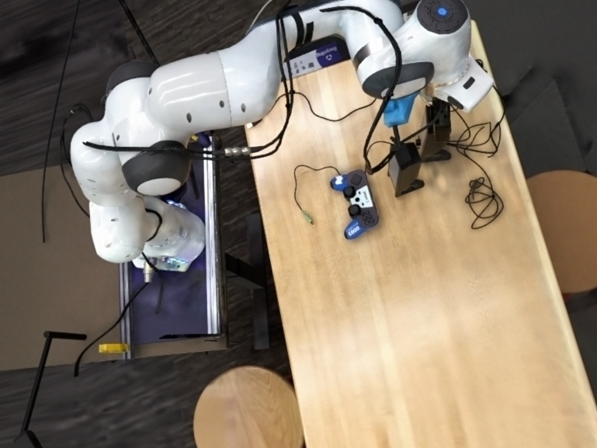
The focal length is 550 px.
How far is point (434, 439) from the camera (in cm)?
115.2
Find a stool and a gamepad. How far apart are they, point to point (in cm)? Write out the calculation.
Stool: at (262, 433), depth ≈ 155.9 cm
Gamepad: at (359, 190), depth ≈ 124.8 cm
Gap in the image plane ≈ 68.7 cm
Depth gap = 155.9 - 124.8 = 31.1 cm
Distance = √(gap in the image plane² + depth gap²) = √(68.7² + 31.1²) = 75.4 cm
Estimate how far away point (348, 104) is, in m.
1.337
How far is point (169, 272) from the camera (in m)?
1.500
